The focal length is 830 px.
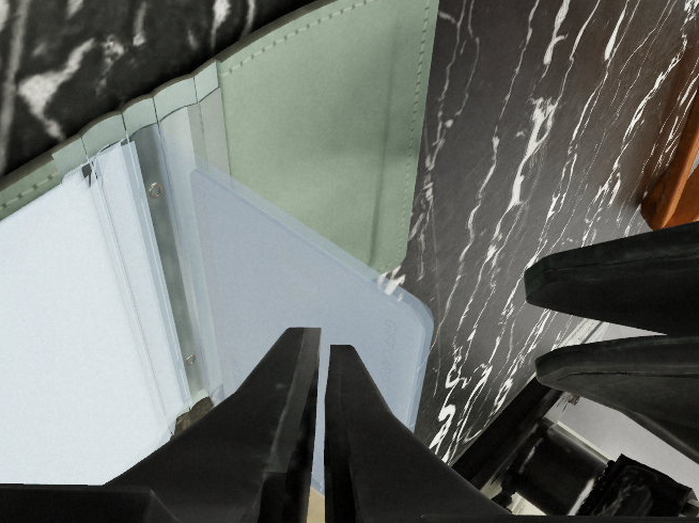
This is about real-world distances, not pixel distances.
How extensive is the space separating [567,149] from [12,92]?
311mm

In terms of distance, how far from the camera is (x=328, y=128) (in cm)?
19.8

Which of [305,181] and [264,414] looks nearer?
[264,414]

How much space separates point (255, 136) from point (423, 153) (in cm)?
9.7

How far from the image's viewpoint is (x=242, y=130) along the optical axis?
0.572ft

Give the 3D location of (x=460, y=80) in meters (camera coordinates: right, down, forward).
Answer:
(0.035, -0.057, 0.259)

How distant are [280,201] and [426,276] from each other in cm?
14.1

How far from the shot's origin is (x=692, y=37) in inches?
18.95

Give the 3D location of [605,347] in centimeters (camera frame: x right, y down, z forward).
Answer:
(5.6, 1.9, 18.1)

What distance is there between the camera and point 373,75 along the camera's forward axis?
0.195 m

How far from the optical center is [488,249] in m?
0.381

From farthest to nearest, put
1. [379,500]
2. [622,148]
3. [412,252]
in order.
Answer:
[622,148], [412,252], [379,500]

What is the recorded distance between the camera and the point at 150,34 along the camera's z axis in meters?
0.146

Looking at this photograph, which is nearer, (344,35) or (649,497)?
(344,35)

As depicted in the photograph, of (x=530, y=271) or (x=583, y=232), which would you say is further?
(x=583, y=232)

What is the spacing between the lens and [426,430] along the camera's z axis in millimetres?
476

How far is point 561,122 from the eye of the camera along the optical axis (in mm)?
366

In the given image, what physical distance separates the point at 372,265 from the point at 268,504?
0.175 metres

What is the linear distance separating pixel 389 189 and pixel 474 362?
267mm

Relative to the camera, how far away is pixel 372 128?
0.684 feet

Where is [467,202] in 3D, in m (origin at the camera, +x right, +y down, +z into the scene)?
(0.046, -0.023, 0.324)

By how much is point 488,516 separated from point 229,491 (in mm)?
44

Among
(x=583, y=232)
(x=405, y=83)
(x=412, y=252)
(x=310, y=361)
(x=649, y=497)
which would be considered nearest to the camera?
(x=310, y=361)
